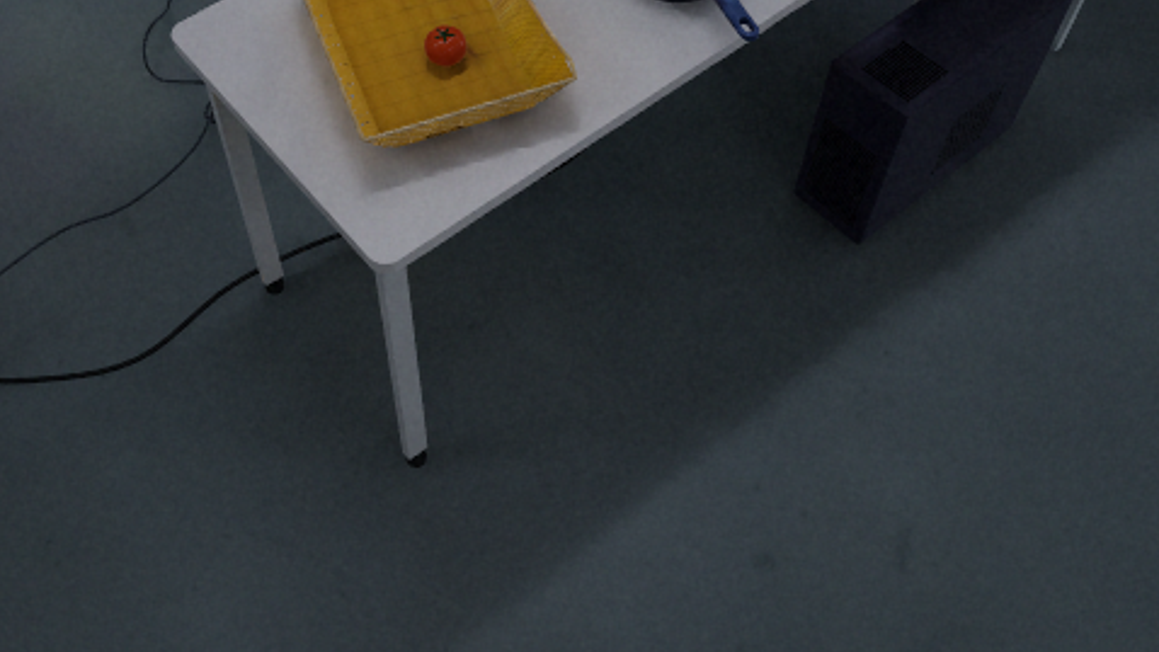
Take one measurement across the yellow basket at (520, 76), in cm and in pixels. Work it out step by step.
True size: about 32.5 cm
Edge pixels: (330, 60), (532, 0)
Size in pixels = sqrt((532 - 330)^2 + (60 - 0)^2) = 211 px
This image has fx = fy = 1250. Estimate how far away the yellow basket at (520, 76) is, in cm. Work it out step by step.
Depth = focal length * true size / size in pixels = 1250 * 32.5 / 211 = 192.5 cm
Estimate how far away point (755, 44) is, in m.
2.94
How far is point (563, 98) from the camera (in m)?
1.88
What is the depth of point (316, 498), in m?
2.30
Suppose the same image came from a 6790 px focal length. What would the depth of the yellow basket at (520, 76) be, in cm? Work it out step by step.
Depth = focal length * true size / size in pixels = 6790 * 32.5 / 211 = 1045.9 cm
